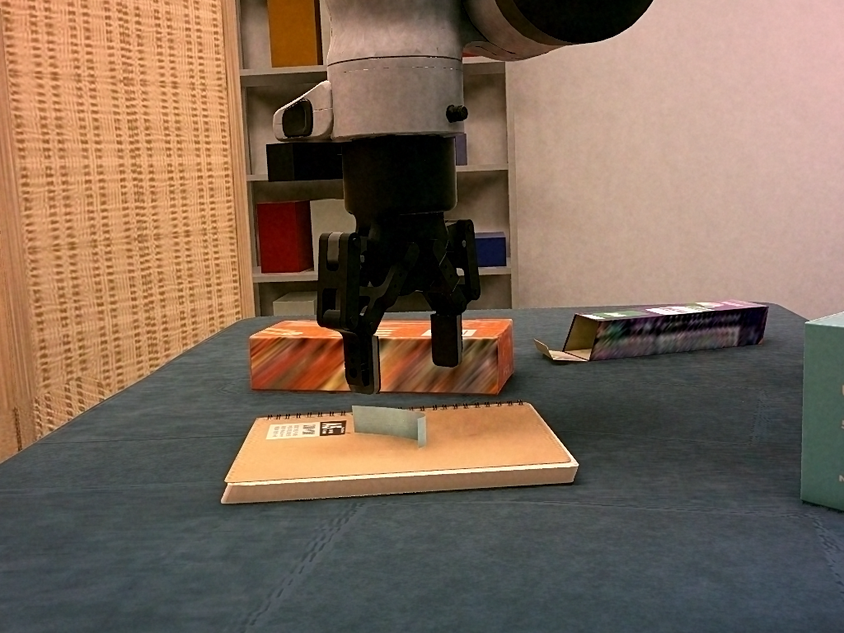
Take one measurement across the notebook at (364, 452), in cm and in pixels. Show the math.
Physical size ~ 21.2 cm
Opposite edges: (235, 460), (559, 440)
Size in pixels = sqrt((559 - 235)**2 + (460 - 440)**2) = 325 px
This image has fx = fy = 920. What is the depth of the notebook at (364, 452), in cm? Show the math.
Depth = focal length * physical size / size in pixels = 920 * 21.2 / 325 = 60.0 cm
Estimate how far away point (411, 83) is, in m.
0.557
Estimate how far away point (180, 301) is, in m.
1.565
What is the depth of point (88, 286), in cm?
140.6
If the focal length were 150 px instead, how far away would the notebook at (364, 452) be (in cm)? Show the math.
Depth = focal length * physical size / size in pixels = 150 * 21.2 / 325 = 9.8 cm
